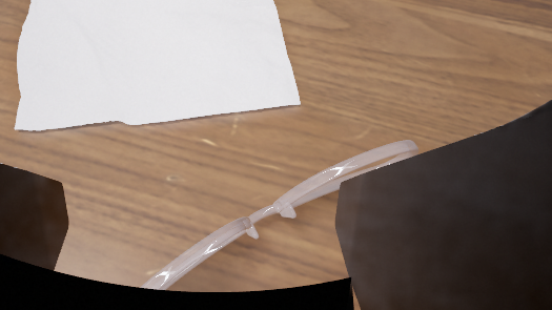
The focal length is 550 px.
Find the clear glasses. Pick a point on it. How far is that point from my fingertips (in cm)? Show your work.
Where the fingertips would meet: pixel (201, 201), depth: about 11.6 cm
Clear glasses: pixel (409, 147), depth: about 20.5 cm
Forward = object depth - fingertip depth = 20.5 - 11.6 = 8.9 cm
Right of the fingertips: about 7.5 cm
Down from the fingertips: about -0.6 cm
Distance = sqrt(forward^2 + right^2 + down^2) = sqrt(8.9^2 + 7.5^2 + (-0.6)^2) = 11.7 cm
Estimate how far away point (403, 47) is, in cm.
28.6
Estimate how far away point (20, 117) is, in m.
0.271
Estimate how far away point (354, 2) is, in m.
0.304
